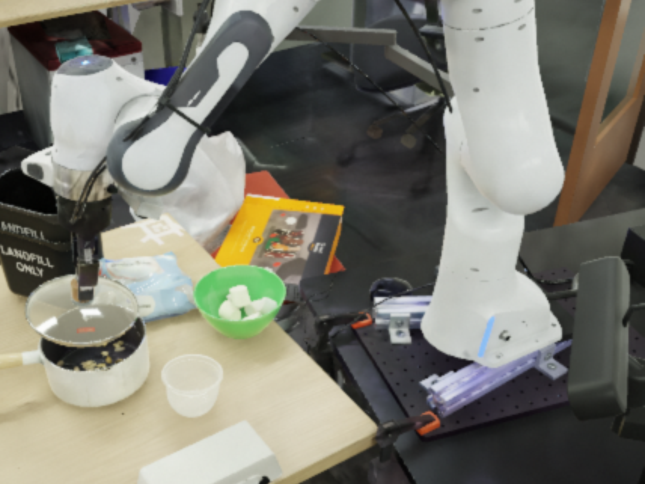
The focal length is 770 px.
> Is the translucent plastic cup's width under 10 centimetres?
Yes.
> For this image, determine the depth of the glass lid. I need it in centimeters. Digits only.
112.5
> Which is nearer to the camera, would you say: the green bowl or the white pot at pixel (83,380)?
white pot
